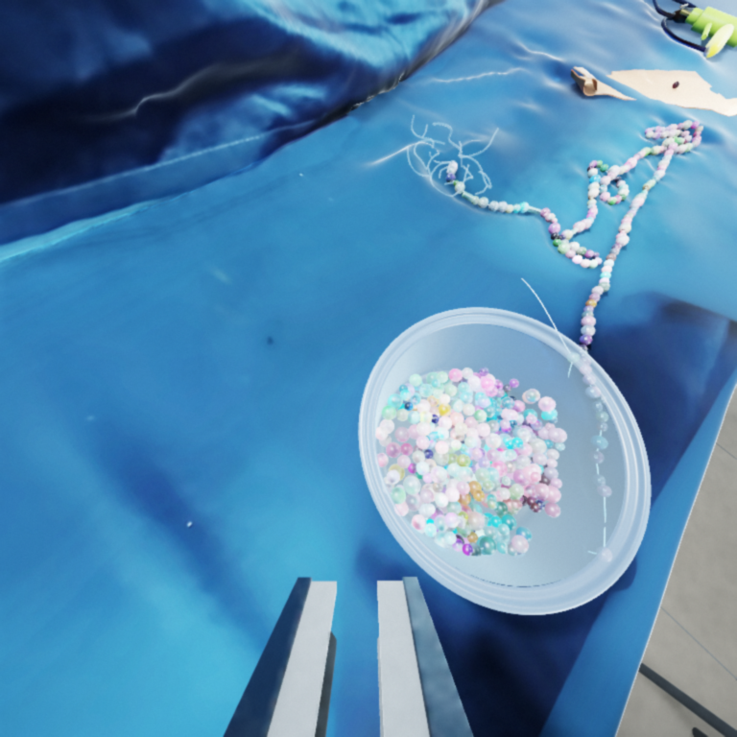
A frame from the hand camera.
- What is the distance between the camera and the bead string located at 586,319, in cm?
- 24.6 cm
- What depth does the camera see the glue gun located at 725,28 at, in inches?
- 19.4 in
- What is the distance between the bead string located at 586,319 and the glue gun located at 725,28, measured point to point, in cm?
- 71.0 cm
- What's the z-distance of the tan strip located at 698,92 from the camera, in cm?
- 43.7 cm
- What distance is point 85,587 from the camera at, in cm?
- 15.7 cm
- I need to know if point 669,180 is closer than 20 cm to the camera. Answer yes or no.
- no
